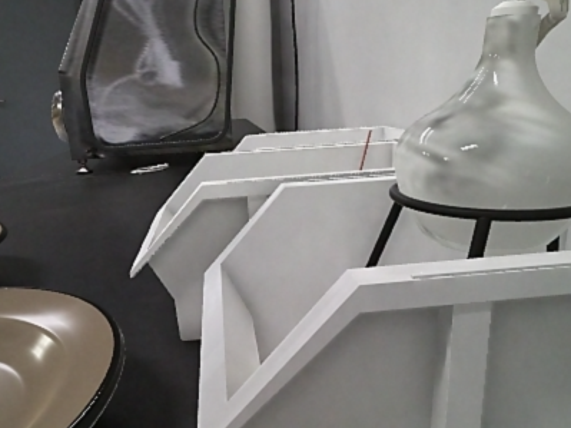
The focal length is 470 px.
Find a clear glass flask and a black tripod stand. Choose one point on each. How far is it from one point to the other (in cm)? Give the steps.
Clear glass flask: at (524, 158), depth: about 17.1 cm
Black tripod stand: at (521, 215), depth: about 17.4 cm
Offset across the image: about 2.1 cm
Depth offset = 17.4 - 17.1 = 0.3 cm
Total distance = sqrt(offset across the image^2 + depth offset^2) = sqrt(2.1^2 + 0.3^2) = 2.1 cm
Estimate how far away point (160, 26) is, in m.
1.06
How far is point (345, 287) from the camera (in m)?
0.14
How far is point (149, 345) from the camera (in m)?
0.34
